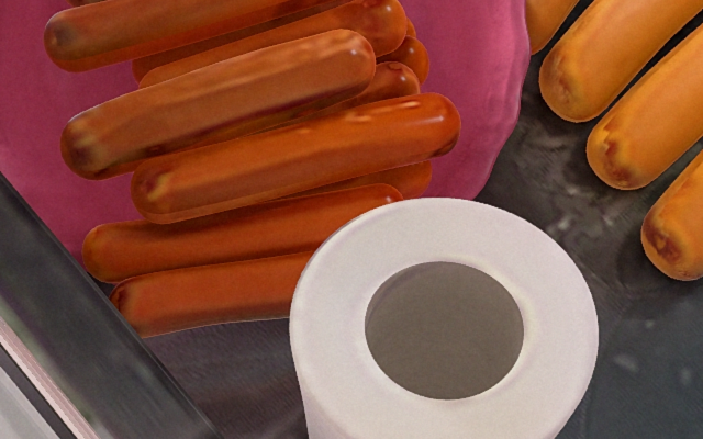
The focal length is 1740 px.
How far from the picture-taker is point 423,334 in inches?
21.65

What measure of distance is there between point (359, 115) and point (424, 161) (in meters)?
0.037

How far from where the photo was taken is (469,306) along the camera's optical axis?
0.504 meters

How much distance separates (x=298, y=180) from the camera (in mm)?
614

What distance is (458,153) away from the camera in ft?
2.151

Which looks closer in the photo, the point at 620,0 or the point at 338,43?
the point at 338,43

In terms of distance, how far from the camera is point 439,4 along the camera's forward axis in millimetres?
690

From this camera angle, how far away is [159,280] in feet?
2.003

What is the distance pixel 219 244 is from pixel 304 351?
0.541 feet

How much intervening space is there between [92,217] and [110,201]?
1.5 centimetres

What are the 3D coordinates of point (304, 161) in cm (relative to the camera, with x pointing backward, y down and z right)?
(-61.1, -2.0, -1.6)

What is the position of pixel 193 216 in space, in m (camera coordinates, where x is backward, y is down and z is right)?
(-0.614, -0.001, -0.056)

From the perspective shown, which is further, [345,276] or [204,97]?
[204,97]

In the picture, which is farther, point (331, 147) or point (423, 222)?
point (331, 147)

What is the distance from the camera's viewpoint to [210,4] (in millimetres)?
635

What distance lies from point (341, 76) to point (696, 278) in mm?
160

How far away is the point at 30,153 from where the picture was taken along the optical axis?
0.659 m
